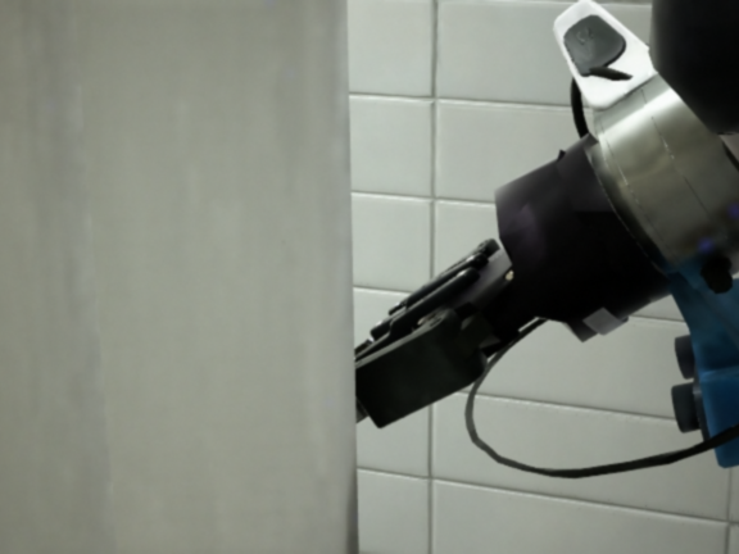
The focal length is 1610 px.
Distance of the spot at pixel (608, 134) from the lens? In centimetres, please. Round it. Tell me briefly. 63 centimeters, roughly.
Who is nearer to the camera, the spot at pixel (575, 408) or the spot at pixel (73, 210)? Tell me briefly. The spot at pixel (73, 210) is nearer the lens.
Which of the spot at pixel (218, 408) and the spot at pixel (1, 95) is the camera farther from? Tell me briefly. That would be the spot at pixel (218, 408).
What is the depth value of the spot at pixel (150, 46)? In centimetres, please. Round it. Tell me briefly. Around 58 centimeters.
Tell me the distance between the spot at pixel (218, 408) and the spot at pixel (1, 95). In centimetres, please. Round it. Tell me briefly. 21 centimeters
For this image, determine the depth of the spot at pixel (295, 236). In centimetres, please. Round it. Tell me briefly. Looks like 60 centimeters.
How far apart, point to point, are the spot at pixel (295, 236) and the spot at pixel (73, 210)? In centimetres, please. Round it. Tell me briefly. Around 15 centimeters.
